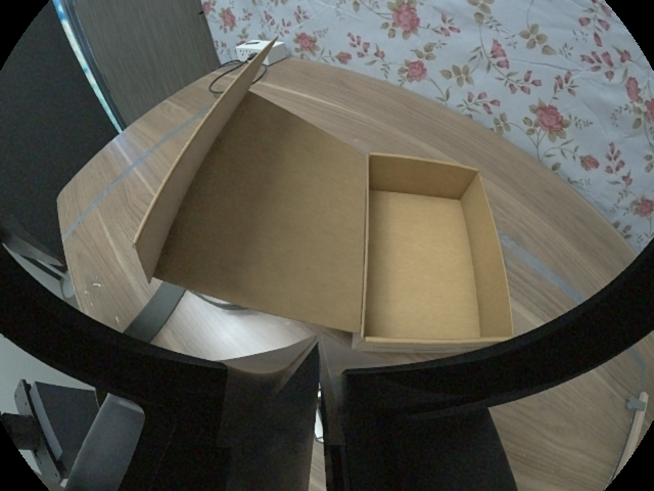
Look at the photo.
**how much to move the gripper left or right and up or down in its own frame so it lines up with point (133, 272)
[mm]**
261 mm to the left, 80 mm down

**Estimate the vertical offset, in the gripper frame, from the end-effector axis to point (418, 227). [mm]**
35 mm down

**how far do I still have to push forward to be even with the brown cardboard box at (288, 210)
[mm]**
106 mm

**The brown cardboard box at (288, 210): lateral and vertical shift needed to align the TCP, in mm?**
25 mm to the left, 19 mm up

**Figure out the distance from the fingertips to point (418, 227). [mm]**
236 mm

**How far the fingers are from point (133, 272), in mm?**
318 mm

